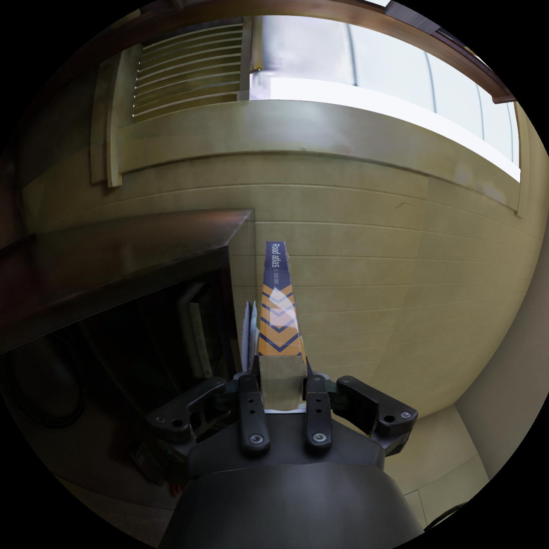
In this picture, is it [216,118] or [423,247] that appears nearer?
[216,118]

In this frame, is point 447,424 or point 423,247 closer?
point 423,247

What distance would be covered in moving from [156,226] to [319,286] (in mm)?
401

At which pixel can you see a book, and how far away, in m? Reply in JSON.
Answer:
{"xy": [279, 323], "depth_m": 0.137}

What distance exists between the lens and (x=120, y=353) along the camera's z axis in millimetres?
292

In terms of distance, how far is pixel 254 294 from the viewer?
0.433 meters

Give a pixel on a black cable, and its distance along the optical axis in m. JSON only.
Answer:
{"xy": [80, 366], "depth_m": 0.189}

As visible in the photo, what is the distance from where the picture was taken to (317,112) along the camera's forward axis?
32.9 centimetres

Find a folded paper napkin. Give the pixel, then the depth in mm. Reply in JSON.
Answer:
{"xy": [253, 339], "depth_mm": 317}

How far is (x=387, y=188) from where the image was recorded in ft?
1.345

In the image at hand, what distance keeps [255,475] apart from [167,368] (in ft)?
0.959

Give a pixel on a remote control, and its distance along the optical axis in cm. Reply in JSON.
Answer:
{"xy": [149, 463], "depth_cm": 25.4}

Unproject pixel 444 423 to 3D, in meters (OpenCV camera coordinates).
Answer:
(1.366, 1.201, 0.932)

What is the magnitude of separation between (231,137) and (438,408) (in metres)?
2.097

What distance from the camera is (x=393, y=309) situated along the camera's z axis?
0.560m

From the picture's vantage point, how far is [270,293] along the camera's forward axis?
0.169 m

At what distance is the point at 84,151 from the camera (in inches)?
13.15

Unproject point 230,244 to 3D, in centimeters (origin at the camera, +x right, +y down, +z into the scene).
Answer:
(-4.0, -2.7, 18.3)

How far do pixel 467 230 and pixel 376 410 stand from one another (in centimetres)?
70.2

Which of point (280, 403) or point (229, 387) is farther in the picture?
point (280, 403)

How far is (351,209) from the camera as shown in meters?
0.435
